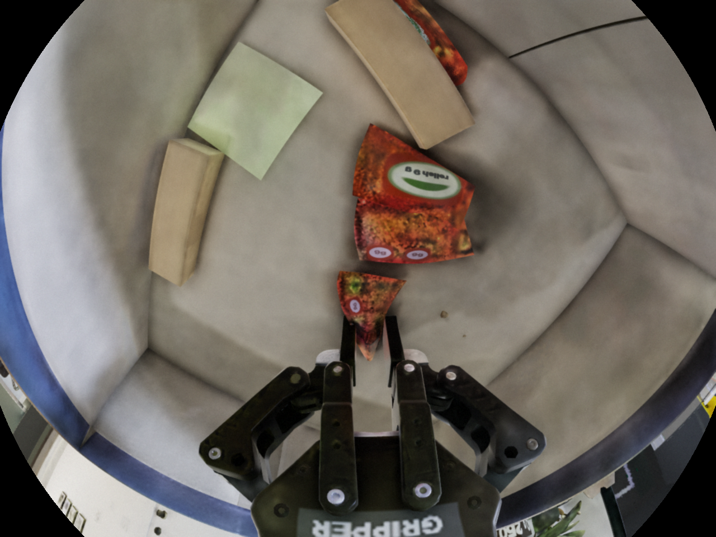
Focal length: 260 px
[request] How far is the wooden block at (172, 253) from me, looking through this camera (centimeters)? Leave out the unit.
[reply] 11.5
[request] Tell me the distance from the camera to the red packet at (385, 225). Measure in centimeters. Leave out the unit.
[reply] 11.9
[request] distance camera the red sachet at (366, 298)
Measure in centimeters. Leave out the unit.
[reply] 13.7
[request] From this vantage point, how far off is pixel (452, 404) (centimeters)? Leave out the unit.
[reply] 11.3
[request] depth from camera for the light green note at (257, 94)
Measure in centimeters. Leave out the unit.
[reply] 9.5
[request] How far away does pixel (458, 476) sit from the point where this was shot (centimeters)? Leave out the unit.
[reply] 6.5
